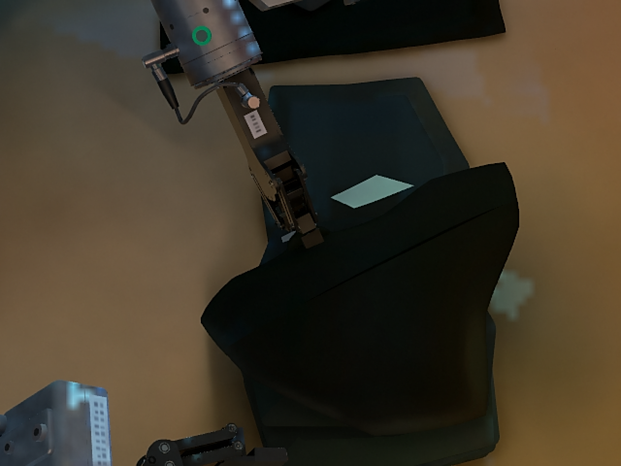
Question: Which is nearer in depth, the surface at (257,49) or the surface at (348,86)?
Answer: The surface at (257,49).

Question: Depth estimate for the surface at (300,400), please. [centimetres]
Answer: Approximately 74.8 cm.

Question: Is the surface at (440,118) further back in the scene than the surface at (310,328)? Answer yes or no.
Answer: Yes.

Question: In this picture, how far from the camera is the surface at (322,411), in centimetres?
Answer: Approximately 74.8 cm.

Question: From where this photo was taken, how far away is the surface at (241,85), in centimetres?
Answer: Approximately 73.0 cm.

